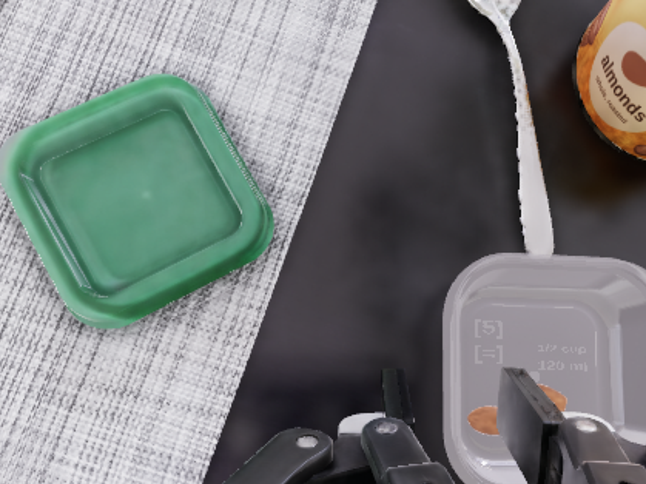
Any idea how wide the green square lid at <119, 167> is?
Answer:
About 9 cm
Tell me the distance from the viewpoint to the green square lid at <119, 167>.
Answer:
About 22 cm
